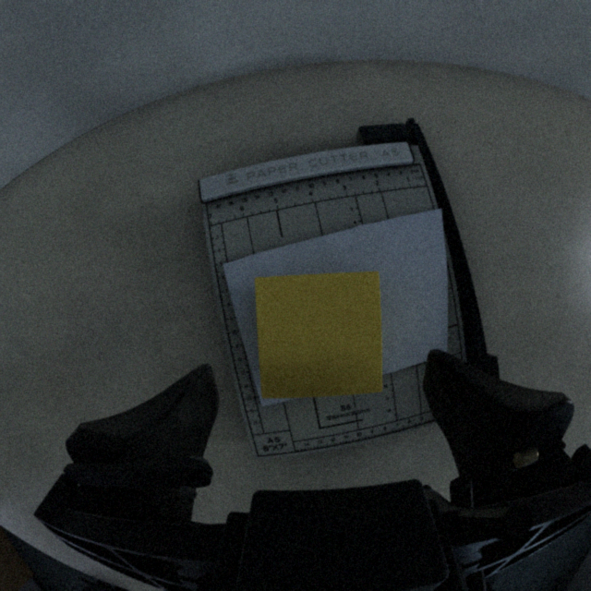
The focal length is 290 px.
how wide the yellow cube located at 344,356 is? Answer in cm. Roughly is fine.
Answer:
6 centimetres
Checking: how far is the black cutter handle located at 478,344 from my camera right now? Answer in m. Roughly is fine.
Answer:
0.18 metres
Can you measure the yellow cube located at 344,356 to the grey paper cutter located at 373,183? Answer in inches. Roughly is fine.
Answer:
5 inches
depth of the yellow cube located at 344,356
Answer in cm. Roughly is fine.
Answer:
13 centimetres
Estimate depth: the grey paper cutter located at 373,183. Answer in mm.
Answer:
197 millimetres
